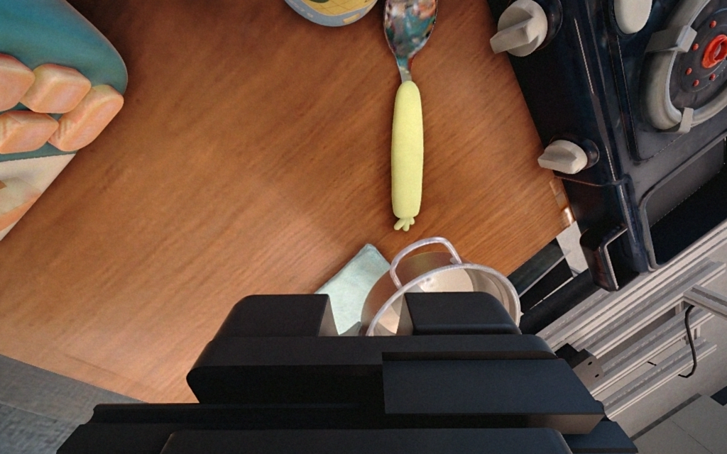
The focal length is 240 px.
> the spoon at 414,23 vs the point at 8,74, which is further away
spoon at 414,23
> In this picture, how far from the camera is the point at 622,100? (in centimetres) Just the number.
14.2
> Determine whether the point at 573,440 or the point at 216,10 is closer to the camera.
point at 573,440
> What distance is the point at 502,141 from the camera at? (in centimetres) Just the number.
18.5
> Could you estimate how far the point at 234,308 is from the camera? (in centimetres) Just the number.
4.9
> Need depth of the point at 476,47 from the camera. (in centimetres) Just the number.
15.5
